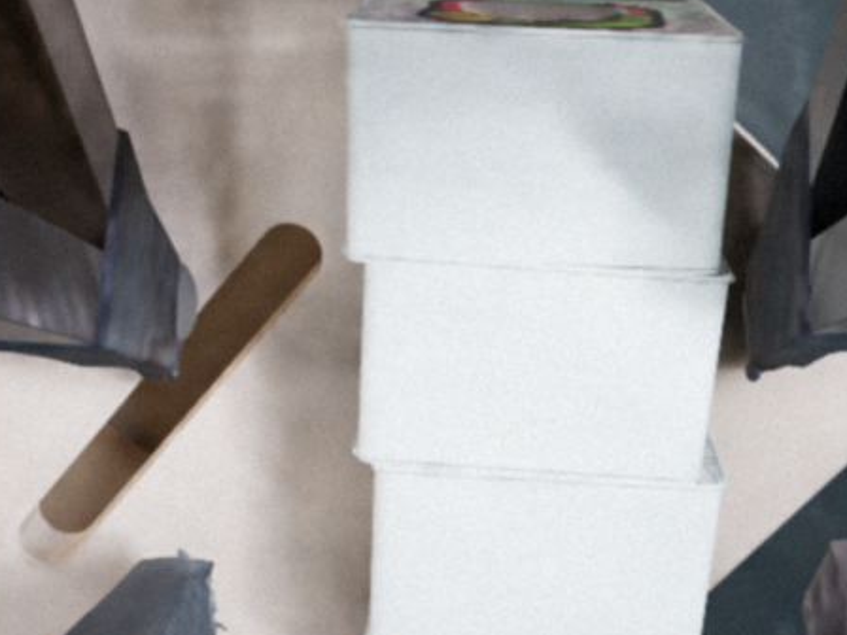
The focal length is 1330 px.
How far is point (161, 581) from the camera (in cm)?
14.1
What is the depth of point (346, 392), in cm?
17.1
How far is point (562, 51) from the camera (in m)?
0.12
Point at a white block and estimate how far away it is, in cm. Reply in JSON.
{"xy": [621, 129], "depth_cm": 12.2}
